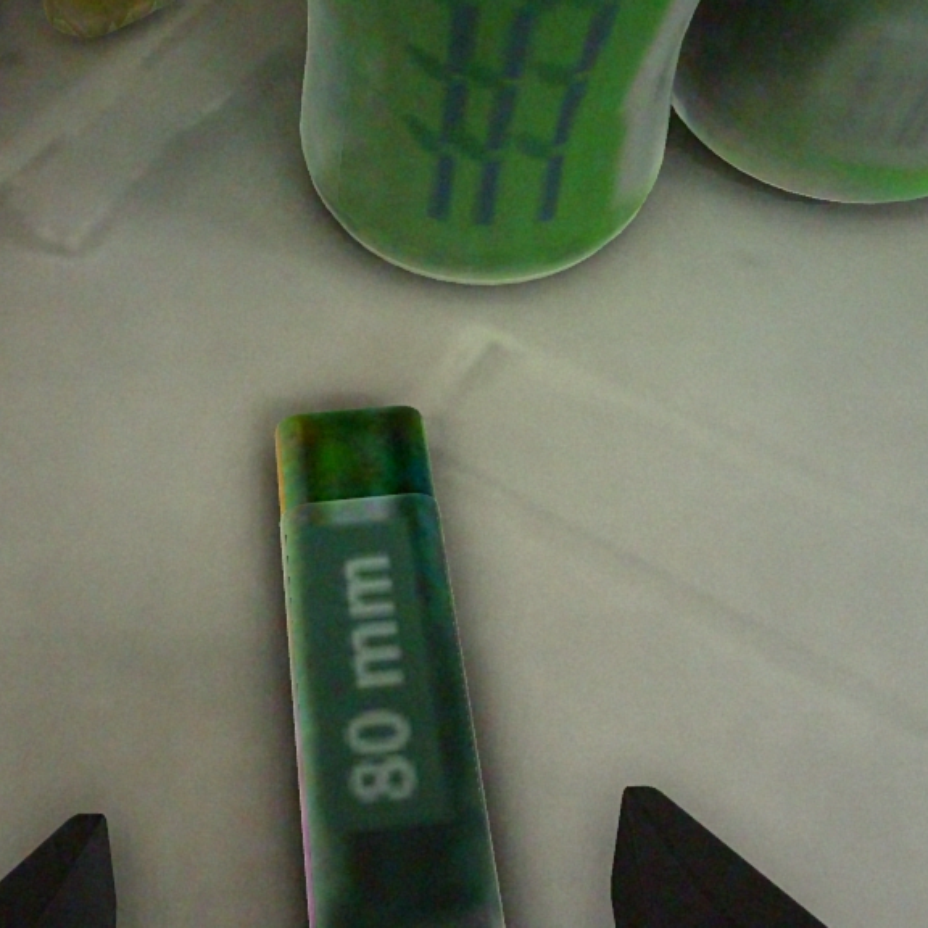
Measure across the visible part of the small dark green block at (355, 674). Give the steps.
True span ≈ 2.1 cm
Endpoints: (291, 680), (463, 665)
Apparent span = √((463 − 291)² + (680 − 665)²) = 173 px
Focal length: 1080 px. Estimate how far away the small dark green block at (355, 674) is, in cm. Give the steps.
Distance from the camera = focal length × true span ÷ apparent span = 1080 × 2.1 ÷ 173 = 13.1 cm
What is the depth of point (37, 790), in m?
0.134
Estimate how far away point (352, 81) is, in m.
0.150
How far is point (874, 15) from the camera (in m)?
0.147
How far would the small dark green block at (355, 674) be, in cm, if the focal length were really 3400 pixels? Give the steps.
Distance from the camera = focal length × true span ÷ apparent span = 3400 × 2.1 ÷ 173 = 41.3 cm
